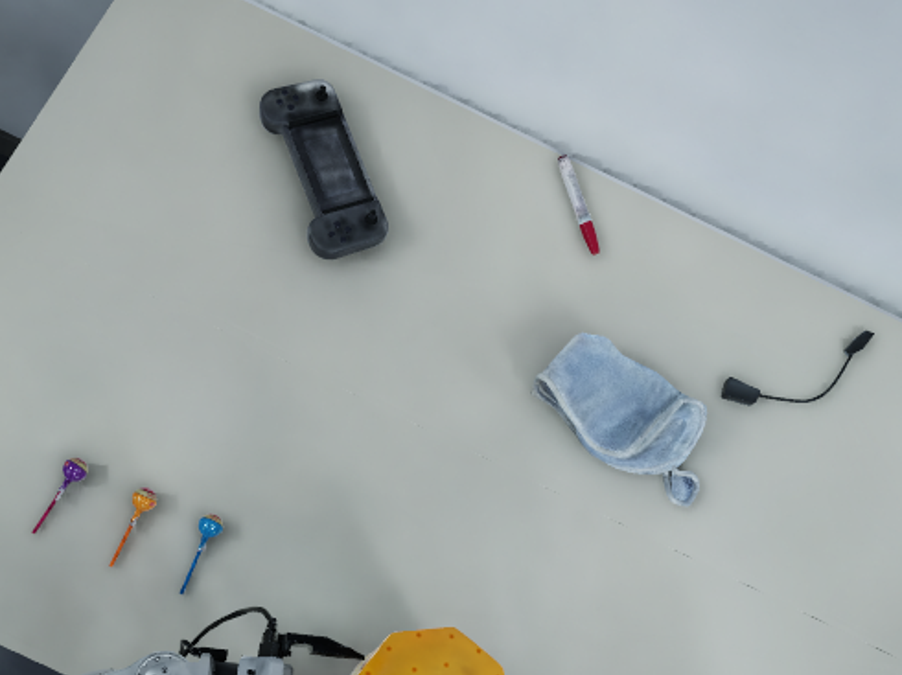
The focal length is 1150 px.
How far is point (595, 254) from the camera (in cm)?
141.7
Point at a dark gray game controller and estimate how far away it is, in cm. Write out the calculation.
Pixel: (310, 107)
Edges: (290, 84), (355, 251)
Size in the image = sqrt((355 - 290)**2 + (251 - 84)**2) = 179 px
Real size ~ 22.0 cm
Depth = focal length * real size / size in the image = 1150 * 22.0 / 179 = 141.3 cm
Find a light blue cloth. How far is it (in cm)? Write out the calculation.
Pixel: (630, 403)
Edges: (550, 363), (686, 455)
Size in the image = sqrt((686 - 550)**2 + (455 - 363)**2) = 164 px
Real size ~ 20.0 cm
Depth = focal length * real size / size in the image = 1150 * 20.0 / 164 = 140.2 cm
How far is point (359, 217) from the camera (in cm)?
134.2
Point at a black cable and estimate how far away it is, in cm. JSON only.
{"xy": [860, 343], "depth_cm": 144.7}
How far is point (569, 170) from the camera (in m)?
1.427
